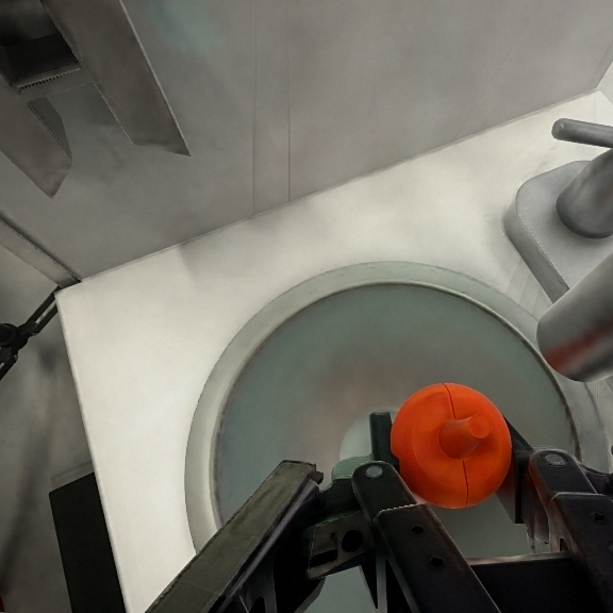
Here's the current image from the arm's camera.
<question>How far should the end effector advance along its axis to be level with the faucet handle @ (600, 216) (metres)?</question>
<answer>That'd be 0.035 metres.</answer>
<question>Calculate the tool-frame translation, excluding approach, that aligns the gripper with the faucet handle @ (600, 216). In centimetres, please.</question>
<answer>Shift 7.5 centimetres to the right and 7.8 centimetres up.</answer>
